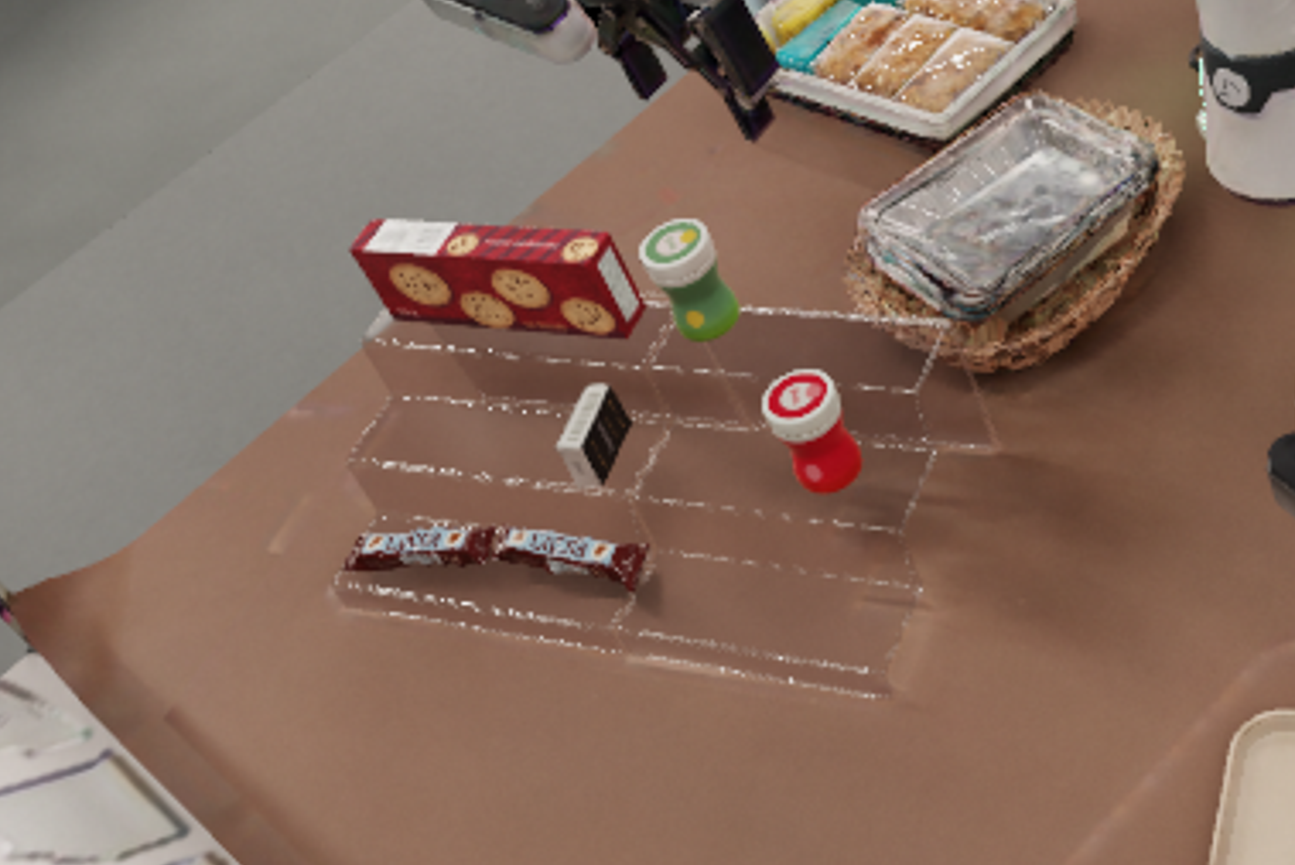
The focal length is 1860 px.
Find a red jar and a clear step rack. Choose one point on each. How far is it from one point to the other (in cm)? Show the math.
Red jar: at (811, 411), depth: about 132.0 cm
Clear step rack: at (739, 600), depth: about 141.7 cm
Gap in the image plane: about 15.3 cm
Depth gap = 141.7 - 132.0 = 9.7 cm
Straight-line distance = sqrt(gap in the image plane^2 + depth gap^2) = sqrt(15.3^2 + 9.7^2) = 18.1 cm
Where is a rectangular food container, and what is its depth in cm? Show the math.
Location: (1078, 203)
Edge pixels: (905, 287), (1118, 127)
Size in the image = sqrt((1118 - 905)^2 + (287 - 127)^2) = 266 px
True size: about 22.9 cm
Depth = focal length * true size / size in the image = 1860 * 22.9 / 266 = 160.1 cm
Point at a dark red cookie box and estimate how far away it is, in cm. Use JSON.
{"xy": [408, 258], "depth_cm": 148.5}
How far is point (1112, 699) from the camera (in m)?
1.30
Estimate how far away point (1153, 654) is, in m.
1.32
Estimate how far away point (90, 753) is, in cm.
155.5
